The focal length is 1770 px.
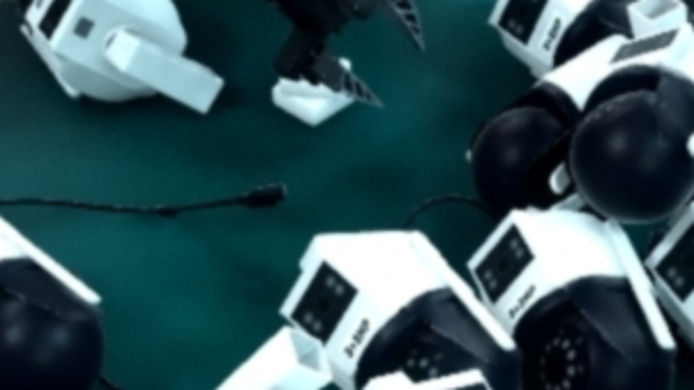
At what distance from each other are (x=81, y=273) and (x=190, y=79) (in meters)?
0.222

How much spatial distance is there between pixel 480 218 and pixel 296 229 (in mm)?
154

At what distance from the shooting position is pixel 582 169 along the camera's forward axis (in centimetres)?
126.2

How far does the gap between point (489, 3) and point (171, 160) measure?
14.81 inches

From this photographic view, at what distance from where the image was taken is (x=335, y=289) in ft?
4.097

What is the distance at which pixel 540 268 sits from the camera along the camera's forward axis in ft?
4.122

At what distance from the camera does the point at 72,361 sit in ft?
4.079

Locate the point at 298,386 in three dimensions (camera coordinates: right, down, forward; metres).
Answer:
(-0.032, 0.126, 1.163)

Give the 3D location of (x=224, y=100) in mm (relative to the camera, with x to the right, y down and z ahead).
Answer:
(-110, -85, 1605)

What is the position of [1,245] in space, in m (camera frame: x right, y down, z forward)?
(-0.250, 0.037, 1.286)

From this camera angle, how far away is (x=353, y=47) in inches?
65.59

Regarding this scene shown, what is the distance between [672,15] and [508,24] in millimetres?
191

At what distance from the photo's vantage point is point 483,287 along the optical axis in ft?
4.258

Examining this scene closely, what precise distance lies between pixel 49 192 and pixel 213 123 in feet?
0.535

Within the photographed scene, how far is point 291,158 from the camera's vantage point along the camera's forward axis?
1538 millimetres

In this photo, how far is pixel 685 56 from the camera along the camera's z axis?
131.7 centimetres

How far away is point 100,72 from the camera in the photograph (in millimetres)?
1552
